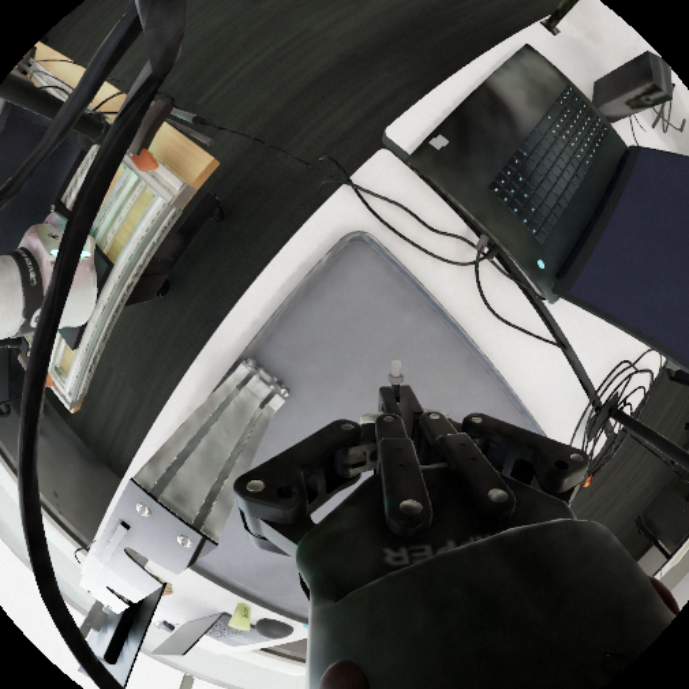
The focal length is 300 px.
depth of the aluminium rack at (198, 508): 18.3 cm
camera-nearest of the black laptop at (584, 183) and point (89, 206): Point (89, 206)
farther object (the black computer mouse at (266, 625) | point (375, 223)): The black computer mouse at (266, 625)
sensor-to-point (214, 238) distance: 101.8 cm
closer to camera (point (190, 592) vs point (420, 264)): Point (420, 264)
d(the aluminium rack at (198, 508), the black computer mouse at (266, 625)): 83.6 cm
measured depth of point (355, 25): 77.3 cm
